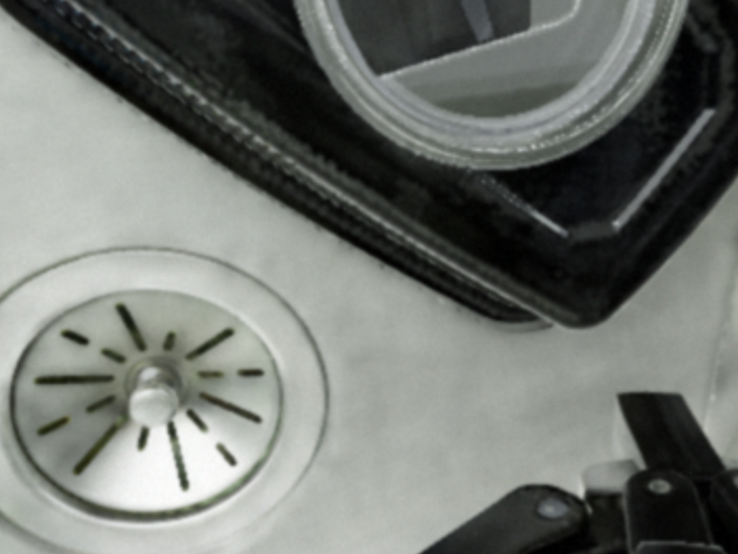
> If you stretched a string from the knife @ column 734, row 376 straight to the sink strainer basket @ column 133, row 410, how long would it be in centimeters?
approximately 23cm
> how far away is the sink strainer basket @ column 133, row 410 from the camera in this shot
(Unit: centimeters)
approximately 27cm
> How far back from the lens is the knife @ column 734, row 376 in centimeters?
approximately 30cm
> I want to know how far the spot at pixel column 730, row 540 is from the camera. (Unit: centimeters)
approximately 12cm
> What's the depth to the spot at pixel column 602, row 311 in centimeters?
approximately 22cm
